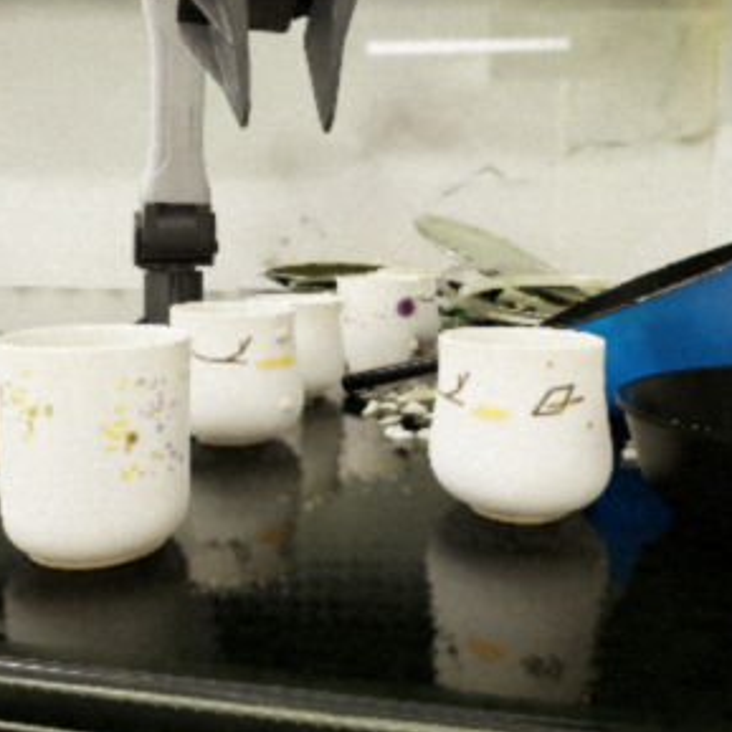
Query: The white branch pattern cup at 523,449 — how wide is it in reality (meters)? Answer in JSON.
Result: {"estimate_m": 0.066}
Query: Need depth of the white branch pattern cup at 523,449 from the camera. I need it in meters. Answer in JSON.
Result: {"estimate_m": 0.271}
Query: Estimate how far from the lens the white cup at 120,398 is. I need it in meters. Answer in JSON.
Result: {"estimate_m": 0.237}
